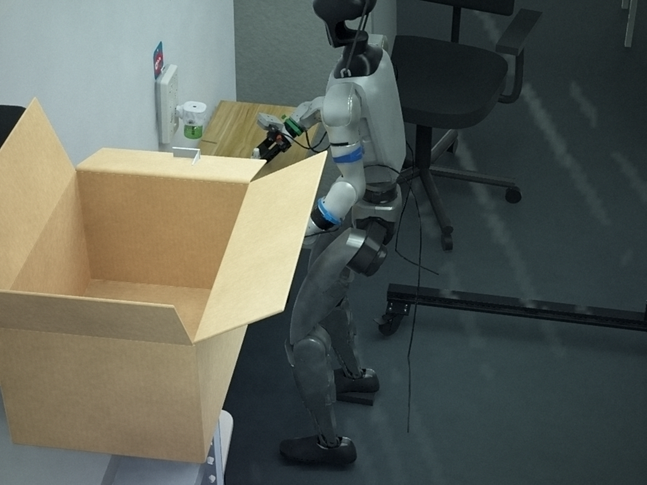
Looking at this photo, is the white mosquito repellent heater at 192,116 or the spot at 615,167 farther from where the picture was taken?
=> spot at 615,167
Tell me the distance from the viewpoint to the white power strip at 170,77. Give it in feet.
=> 10.2
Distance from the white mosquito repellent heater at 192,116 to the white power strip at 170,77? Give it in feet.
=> 0.4
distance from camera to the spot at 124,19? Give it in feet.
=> 9.2
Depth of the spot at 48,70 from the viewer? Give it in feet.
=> 7.9
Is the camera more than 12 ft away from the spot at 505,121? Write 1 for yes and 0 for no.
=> 1
